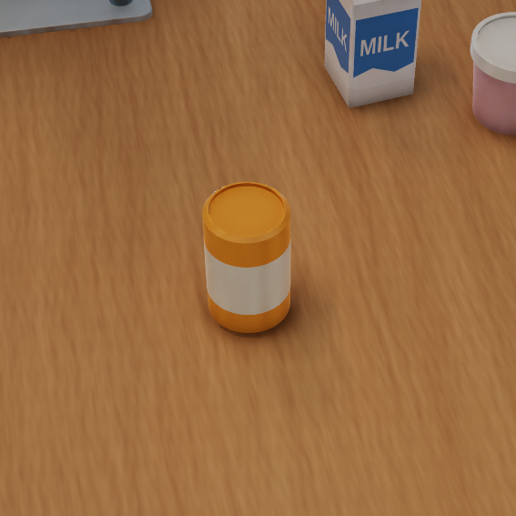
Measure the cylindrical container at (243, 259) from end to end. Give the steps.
True span ~ 7.6 cm
Opposite edges: (245, 182), (250, 332)
Span in the image = sqrt((250 - 245)**2 + (332 - 182)**2) = 150 px
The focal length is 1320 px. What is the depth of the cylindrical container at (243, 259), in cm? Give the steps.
Depth = focal length * true span / span in the image = 1320 * 7.6 / 150 = 66.9 cm
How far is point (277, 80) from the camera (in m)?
0.80
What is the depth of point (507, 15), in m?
0.76
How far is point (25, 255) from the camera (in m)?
0.70
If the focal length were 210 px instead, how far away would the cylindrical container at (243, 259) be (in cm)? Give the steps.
Depth = focal length * true span / span in the image = 210 * 7.6 / 150 = 10.6 cm
